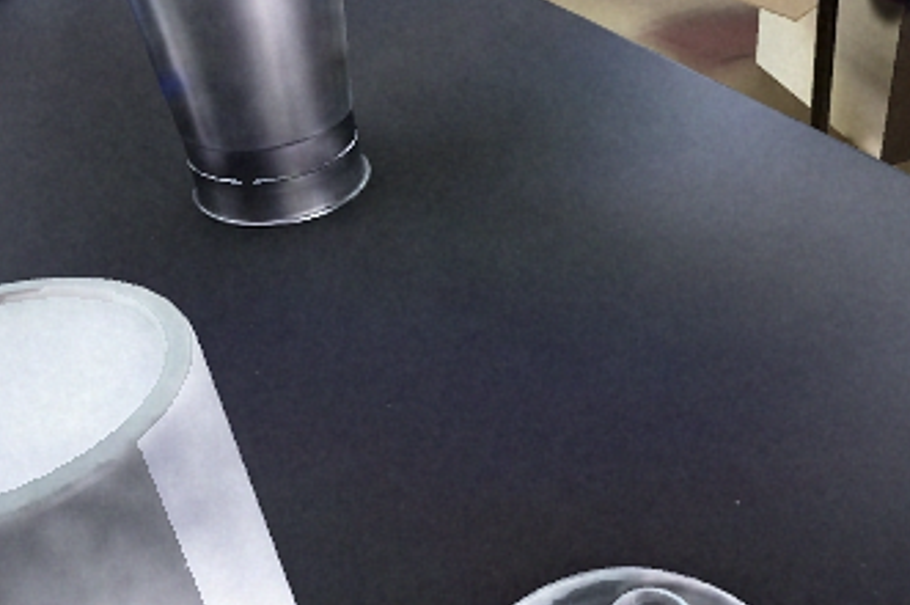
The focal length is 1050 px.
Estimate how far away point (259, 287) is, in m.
0.428
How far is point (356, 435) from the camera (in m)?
0.350
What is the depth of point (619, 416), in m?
0.348
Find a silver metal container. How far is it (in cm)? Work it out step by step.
Location: (279, 45)
Opposite edges: (148, 55), (345, 27)
Size in pixels = sqrt((345 - 148)^2 + (55 - 27)^2) = 199 px
Actual size: about 8.1 cm
Distance = focal length * actual size / size in pixels = 1050 * 8.1 / 199 = 42.7 cm
